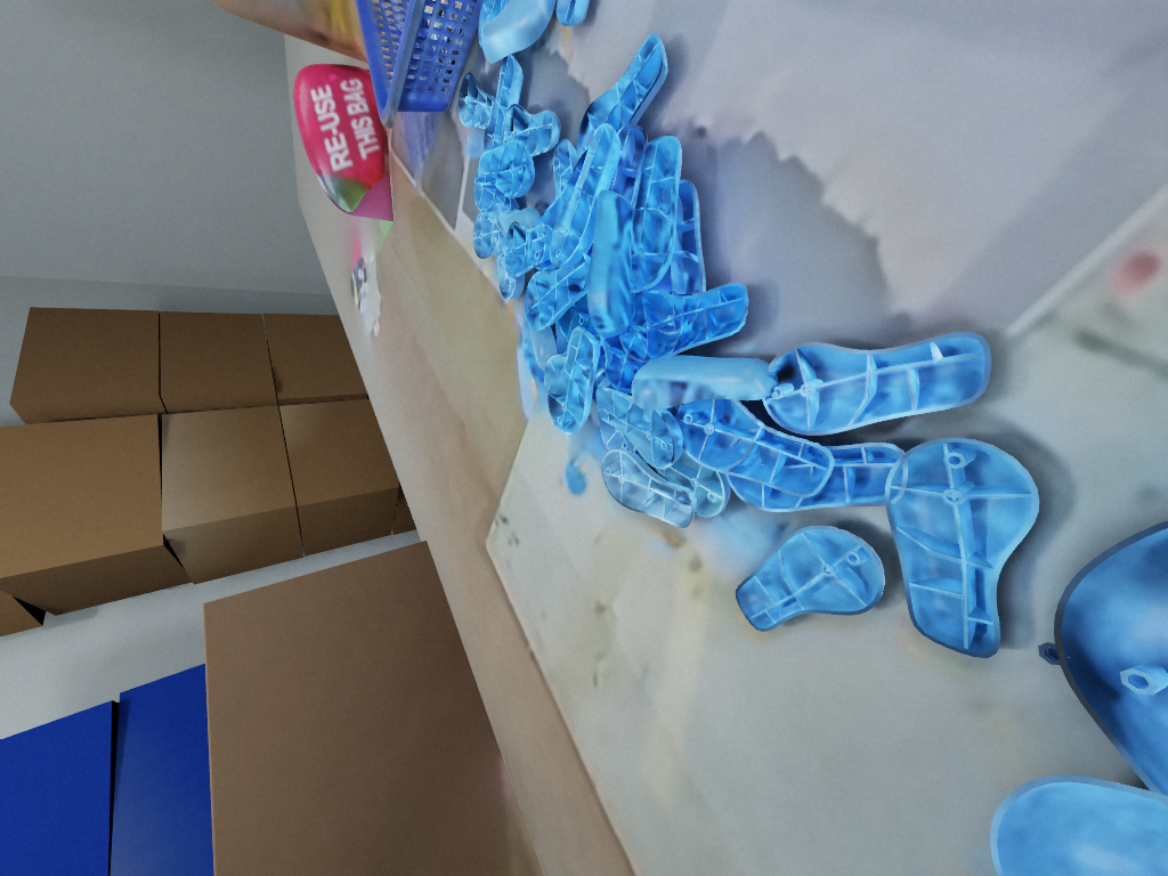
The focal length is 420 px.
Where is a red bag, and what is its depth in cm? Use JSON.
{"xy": [362, 147], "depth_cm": 58.7}
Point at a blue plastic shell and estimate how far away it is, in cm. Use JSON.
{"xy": [958, 565], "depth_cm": 14.6}
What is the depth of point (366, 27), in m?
0.417
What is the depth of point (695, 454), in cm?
20.8
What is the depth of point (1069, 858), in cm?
11.4
